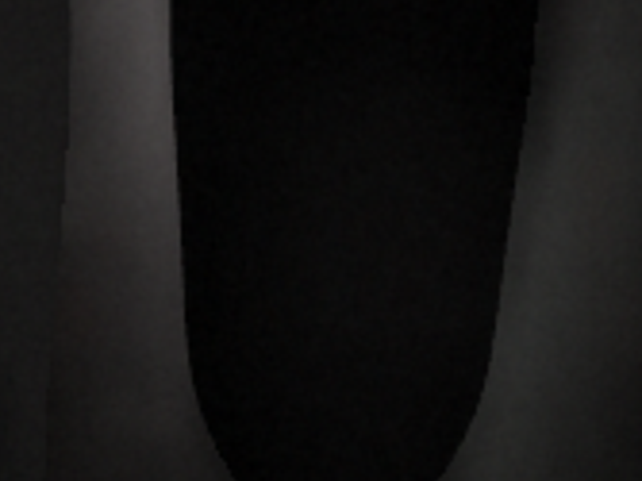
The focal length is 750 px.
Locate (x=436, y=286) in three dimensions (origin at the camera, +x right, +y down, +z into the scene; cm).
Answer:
(1.9, 0.8, 11.9)

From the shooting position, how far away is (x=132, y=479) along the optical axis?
2.97 inches

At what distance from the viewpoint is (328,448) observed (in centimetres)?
12.3

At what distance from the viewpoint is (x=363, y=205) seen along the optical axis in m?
0.112

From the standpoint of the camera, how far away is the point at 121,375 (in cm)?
7.7

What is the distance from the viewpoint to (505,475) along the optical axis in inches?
3.67

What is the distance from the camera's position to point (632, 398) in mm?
58

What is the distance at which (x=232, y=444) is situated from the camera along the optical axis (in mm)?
127

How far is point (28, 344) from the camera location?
0.183ft

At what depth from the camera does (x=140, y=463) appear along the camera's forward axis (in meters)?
0.080

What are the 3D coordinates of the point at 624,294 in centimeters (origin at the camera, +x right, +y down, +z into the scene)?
(2.6, 0.5, 6.2)
